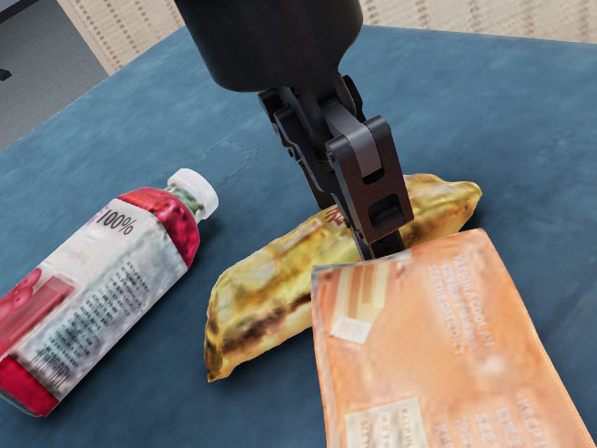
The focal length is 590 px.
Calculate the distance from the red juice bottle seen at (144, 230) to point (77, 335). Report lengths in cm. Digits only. 7.3
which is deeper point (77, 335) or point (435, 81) point (435, 81)
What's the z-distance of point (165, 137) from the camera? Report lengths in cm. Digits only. 57.1
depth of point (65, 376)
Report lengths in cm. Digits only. 34.7
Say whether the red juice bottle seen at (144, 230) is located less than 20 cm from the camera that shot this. No.
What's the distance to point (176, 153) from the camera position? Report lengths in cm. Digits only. 53.8
